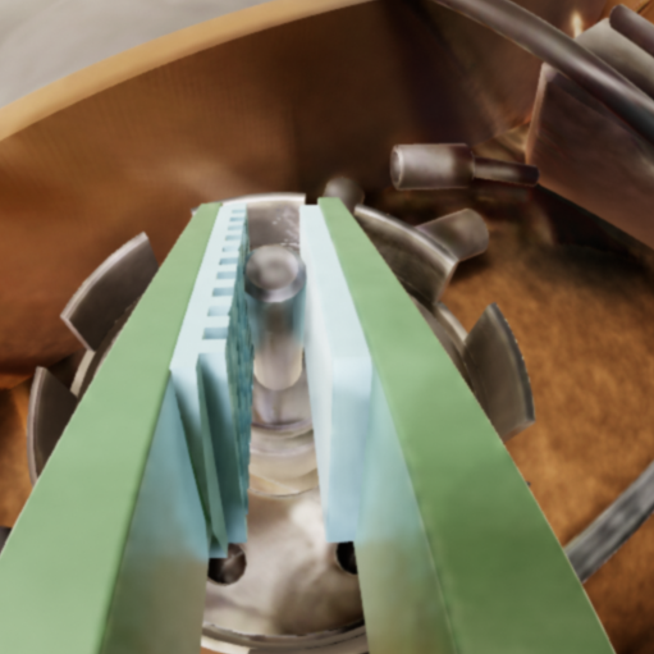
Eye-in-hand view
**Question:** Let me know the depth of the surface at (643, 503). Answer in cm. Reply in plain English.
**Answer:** In this image, the depth of the surface at (643, 503) is roughly 16.7 centimetres.

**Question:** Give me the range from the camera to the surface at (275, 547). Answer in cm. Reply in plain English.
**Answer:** The range from the camera to the surface at (275, 547) is 11.7 centimetres.

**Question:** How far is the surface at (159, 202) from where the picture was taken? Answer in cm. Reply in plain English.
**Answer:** The estimated depth of the surface at (159, 202) from the camera is 14.9 centimetres.

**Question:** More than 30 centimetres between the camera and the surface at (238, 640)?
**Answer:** no

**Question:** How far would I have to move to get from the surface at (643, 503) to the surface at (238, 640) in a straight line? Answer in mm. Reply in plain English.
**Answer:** The distance of the surface at (643, 503) from the surface at (238, 640) is about 160 millimetres.

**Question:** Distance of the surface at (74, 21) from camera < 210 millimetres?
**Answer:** no

